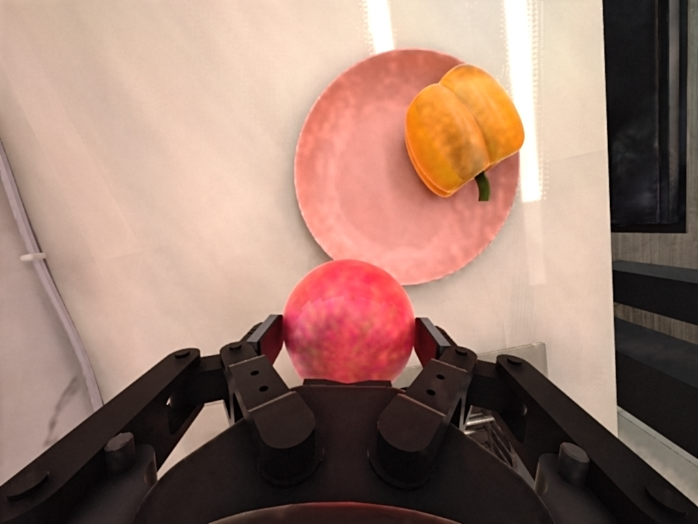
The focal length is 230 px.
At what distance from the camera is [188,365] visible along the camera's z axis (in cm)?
8.7

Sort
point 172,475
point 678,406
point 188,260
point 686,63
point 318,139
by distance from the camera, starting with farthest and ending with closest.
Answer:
1. point 678,406
2. point 686,63
3. point 188,260
4. point 318,139
5. point 172,475

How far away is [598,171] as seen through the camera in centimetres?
23.2

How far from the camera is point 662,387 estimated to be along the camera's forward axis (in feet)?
1.45

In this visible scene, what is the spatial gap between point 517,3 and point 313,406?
352mm

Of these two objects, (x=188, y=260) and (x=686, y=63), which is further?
(x=686, y=63)

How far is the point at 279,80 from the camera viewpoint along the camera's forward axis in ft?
0.72

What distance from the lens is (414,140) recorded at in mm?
176

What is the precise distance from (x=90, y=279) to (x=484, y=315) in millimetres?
430

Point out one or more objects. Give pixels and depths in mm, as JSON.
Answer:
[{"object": "red fruit", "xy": [371, 329], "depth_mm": 116}, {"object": "orange bell pepper", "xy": [464, 136], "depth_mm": 155}]

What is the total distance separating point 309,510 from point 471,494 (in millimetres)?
44

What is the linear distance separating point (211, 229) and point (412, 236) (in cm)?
20.8

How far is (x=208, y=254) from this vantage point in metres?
0.24

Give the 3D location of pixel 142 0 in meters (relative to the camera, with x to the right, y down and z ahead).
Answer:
(-0.188, -0.238, 0.210)

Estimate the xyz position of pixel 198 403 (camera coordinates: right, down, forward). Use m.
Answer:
(-0.060, 0.056, 0.092)

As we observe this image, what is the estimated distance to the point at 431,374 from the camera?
0.07m

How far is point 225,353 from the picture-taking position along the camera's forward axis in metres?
0.10

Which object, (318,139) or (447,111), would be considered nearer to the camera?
(447,111)
